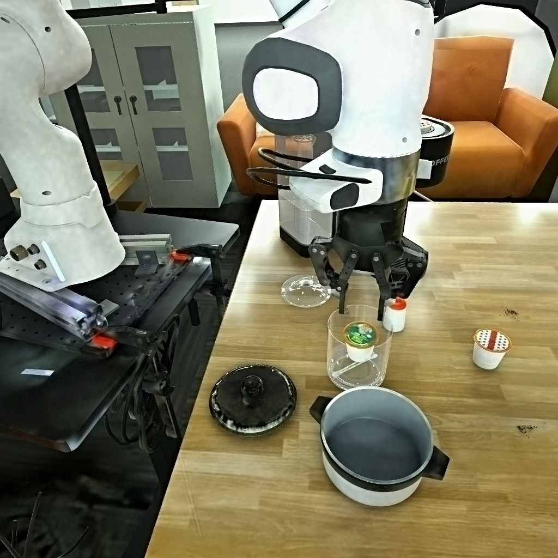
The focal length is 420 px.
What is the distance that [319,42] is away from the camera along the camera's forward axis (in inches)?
14.48

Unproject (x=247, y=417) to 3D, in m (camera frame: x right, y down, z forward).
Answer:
(-0.042, 0.182, 0.556)

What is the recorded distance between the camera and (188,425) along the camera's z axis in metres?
0.568

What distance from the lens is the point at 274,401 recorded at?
57.4 cm

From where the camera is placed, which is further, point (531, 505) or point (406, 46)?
point (531, 505)

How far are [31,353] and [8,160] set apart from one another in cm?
29.7

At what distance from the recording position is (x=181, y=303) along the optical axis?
0.774 m

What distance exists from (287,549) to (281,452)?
11.0 centimetres

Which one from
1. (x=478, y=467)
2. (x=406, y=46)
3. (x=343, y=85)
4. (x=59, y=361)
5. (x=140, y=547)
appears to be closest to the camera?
(x=406, y=46)

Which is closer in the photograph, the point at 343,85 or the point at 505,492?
the point at 343,85

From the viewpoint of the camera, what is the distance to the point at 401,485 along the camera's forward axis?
437 millimetres

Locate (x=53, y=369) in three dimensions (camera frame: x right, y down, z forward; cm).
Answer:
(-34.3, 13.8, 64.4)

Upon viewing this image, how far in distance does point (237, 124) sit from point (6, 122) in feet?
6.081

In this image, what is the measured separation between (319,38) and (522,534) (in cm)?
53.0

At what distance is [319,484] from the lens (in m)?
0.496

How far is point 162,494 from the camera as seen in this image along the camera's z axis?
3.790 feet

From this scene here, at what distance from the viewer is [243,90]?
16.54 inches
